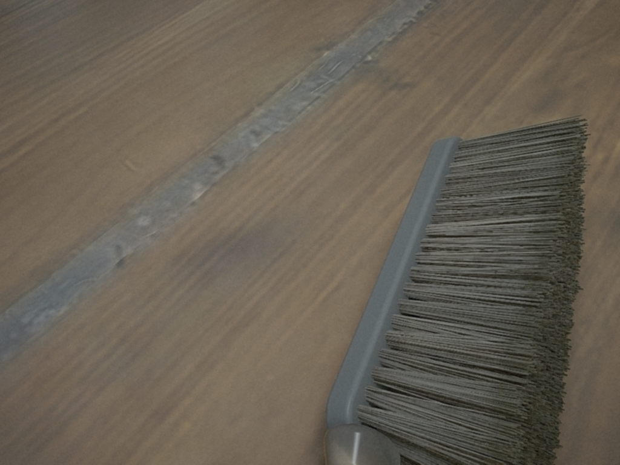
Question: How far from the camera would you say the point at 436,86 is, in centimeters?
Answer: ~31.0 cm.

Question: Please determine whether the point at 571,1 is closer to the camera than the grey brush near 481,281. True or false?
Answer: False.

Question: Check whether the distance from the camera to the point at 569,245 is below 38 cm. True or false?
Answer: True.

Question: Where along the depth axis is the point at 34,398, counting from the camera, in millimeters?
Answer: ~207 mm.

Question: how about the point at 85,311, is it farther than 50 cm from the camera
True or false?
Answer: False.

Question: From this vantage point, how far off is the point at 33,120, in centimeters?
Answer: ~30.9 cm.

